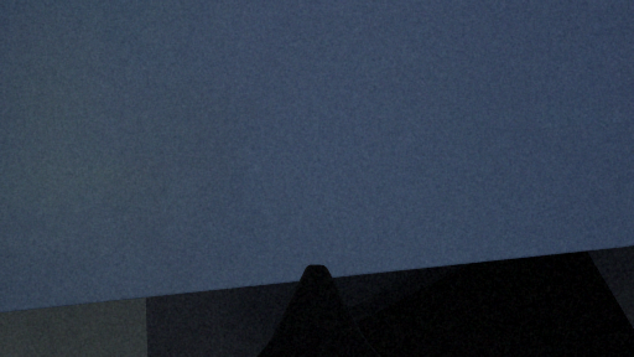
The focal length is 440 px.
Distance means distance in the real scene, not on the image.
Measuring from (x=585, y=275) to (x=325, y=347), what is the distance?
0.806 meters

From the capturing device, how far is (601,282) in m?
0.729

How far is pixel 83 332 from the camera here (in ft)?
1.349

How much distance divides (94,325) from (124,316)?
0.069 meters

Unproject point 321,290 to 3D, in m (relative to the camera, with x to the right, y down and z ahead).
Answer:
(0.001, 0.023, 0.089)

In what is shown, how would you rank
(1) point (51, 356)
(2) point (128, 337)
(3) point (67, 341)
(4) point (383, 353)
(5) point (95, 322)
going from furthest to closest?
(4) point (383, 353)
(2) point (128, 337)
(5) point (95, 322)
(3) point (67, 341)
(1) point (51, 356)

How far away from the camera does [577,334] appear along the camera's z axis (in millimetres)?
714

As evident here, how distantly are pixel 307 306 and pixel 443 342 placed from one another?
0.704m

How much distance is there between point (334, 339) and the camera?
71 mm

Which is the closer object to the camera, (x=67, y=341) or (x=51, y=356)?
(x=51, y=356)

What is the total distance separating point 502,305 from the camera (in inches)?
28.44

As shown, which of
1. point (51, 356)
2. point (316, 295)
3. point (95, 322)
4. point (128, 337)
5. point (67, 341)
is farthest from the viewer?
point (128, 337)

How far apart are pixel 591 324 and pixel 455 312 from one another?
0.722ft

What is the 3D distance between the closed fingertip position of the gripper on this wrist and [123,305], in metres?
0.463

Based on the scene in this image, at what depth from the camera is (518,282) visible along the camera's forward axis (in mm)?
729

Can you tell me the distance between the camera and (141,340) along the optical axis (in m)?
0.541

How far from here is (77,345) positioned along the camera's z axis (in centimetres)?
39.9

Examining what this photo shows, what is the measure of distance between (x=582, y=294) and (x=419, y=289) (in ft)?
0.870

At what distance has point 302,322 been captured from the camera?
76 mm

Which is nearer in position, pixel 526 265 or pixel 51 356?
pixel 51 356

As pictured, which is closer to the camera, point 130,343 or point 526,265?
point 130,343

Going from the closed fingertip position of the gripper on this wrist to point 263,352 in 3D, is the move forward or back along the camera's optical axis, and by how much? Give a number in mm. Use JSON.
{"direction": "back", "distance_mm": 41}

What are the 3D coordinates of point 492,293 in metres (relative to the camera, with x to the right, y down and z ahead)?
(0.287, 0.188, 0.726)

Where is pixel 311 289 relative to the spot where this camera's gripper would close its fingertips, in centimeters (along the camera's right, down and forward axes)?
(-0.1, -0.3, -1.9)

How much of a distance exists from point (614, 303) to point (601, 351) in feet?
0.265

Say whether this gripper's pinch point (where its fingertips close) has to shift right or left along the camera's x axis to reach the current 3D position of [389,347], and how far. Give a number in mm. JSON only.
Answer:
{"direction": "right", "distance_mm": 116}

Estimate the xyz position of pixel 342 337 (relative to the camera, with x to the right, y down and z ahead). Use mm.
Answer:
(4, 26, 72)
